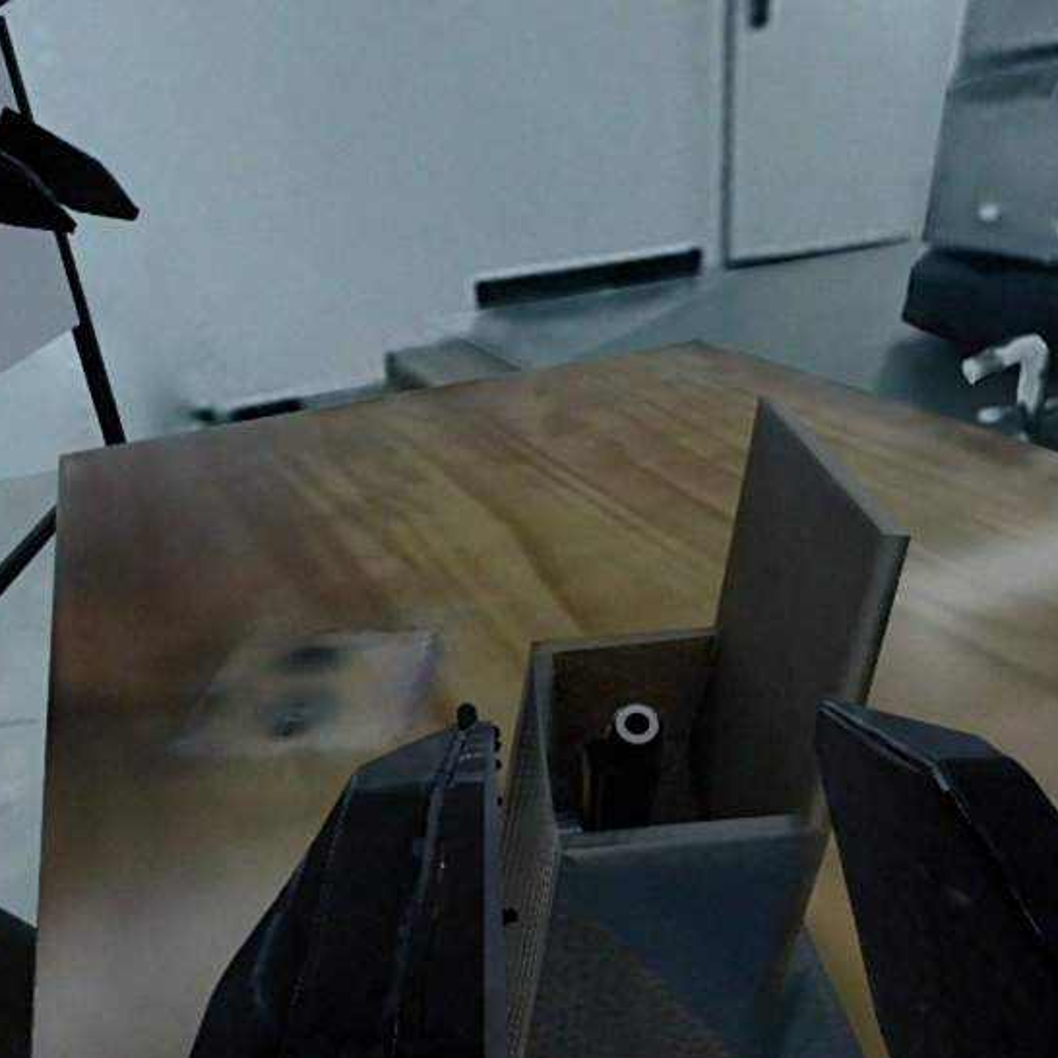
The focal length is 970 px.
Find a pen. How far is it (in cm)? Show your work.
Location: (636, 762)
Edges: (583, 767), (662, 767)
Size in pixels = 662 - 583 = 79 px
Actual size ~ 1.4 cm
Depth = focal length * actual size / size in pixels = 970 * 1.4 / 79 = 17.2 cm
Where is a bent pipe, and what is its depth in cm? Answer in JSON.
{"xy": [1035, 384], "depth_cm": 175.5}
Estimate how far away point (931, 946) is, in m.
0.07
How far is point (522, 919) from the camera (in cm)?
23.3
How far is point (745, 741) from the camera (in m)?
0.22
